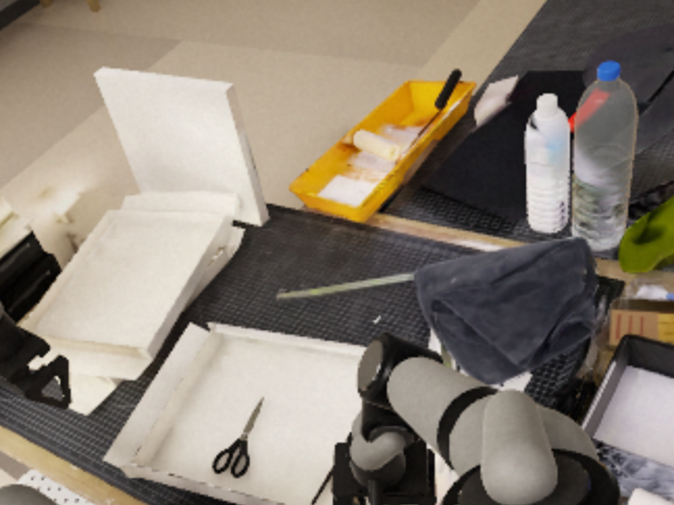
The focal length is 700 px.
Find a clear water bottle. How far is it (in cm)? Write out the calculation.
Location: (602, 142)
Edge pixels: (574, 163), (632, 165)
Size in pixels = √((632 - 574)² + (165 - 163)²) = 58 px
Actual size ≈ 7.6 cm
Distance = focal length × actual size / size in pixels = 700 × 7.6 / 58 = 91.7 cm
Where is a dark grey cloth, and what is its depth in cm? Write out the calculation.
Location: (475, 316)
Edge pixels: (435, 333), (594, 293)
Size in pixels = √((594 - 435)² + (333 - 293)²) = 164 px
Actual size ≈ 23.7 cm
Distance = focal length × actual size / size in pixels = 700 × 23.7 / 164 = 101.2 cm
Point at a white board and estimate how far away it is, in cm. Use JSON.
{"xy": [196, 125], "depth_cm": 121.2}
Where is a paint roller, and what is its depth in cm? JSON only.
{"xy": [390, 146], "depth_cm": 126.7}
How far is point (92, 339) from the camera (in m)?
1.15
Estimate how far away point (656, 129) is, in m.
1.22
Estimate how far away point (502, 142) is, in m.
1.30
